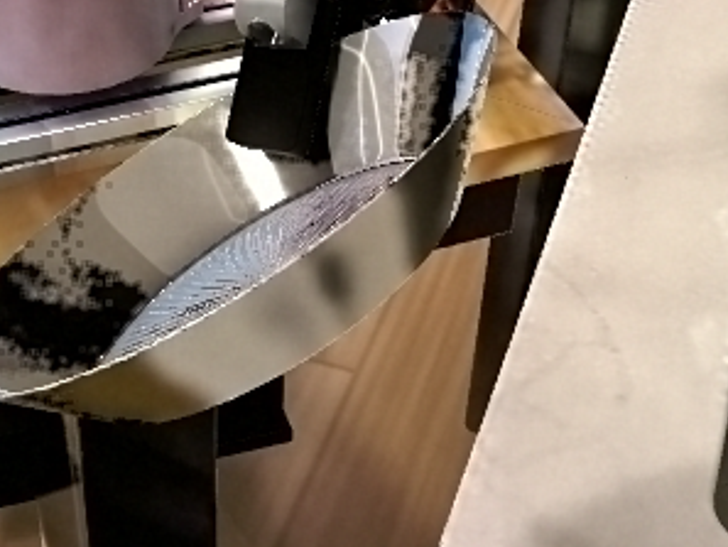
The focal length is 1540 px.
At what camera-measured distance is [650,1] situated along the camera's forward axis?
782 mm

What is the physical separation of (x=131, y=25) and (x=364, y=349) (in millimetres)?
1013

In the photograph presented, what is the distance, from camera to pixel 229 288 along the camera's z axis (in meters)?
0.334

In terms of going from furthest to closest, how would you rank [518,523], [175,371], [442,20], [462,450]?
1. [462,450]
2. [518,523]
3. [442,20]
4. [175,371]

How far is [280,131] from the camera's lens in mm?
358

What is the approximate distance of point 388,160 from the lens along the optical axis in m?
0.348

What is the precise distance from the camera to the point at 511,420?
1.842 ft

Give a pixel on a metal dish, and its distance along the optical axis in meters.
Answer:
(202, 236), 0.365 meters

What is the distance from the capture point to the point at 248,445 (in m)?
1.633

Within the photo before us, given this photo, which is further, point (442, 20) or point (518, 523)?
point (518, 523)

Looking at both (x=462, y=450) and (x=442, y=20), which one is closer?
(x=442, y=20)

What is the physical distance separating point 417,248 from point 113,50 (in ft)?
2.225

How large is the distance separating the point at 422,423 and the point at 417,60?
1.494m

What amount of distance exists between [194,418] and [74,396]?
31.61 inches

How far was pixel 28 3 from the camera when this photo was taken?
0.899 meters

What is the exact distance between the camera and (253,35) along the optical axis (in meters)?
0.358

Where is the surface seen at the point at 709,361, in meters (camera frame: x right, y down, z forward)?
(0.131, 0.033, 0.590)

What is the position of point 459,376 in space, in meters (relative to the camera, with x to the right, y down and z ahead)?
(0.116, 0.125, 1.879)
